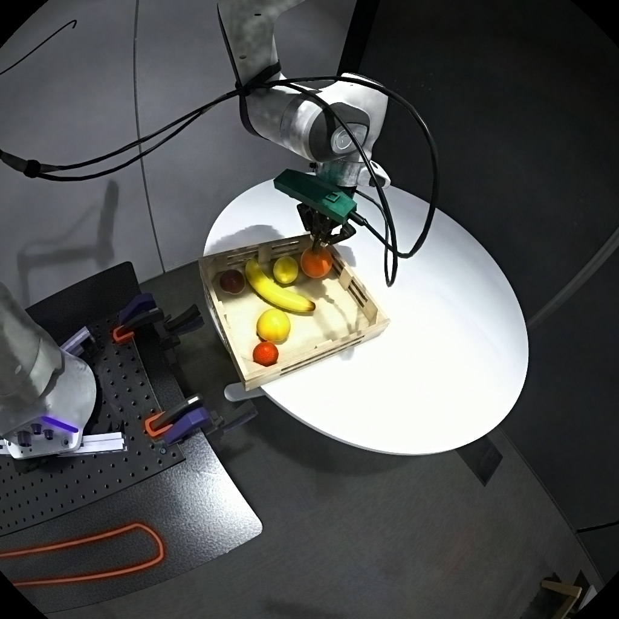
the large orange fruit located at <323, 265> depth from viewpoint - 58.4 cm.
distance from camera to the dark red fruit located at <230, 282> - 51.8 cm.
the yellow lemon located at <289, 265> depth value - 56.6 cm.
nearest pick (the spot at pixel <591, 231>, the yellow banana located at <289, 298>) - The yellow banana located at <289, 298>.
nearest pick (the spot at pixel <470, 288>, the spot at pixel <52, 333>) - The spot at pixel <52, 333>.
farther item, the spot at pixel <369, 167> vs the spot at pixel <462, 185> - The spot at pixel <462, 185>.
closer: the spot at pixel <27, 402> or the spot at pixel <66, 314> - The spot at pixel <27, 402>.
